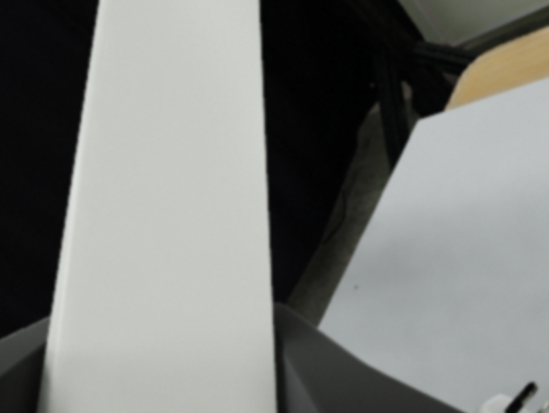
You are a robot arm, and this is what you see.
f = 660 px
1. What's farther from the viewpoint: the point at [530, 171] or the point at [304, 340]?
Ranking the point at [530, 171] and the point at [304, 340] by depth, the farther comes out as the point at [530, 171].
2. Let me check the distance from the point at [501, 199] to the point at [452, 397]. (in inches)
The segment joining the point at [501, 199] and the point at [452, 397] has a length of 5.8 inches.
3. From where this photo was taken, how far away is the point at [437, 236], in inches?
Measured from the camera, the point at [437, 236] is 18.7 inches away.
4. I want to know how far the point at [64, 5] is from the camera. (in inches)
The point at [64, 5] sits 56.9 inches from the camera.
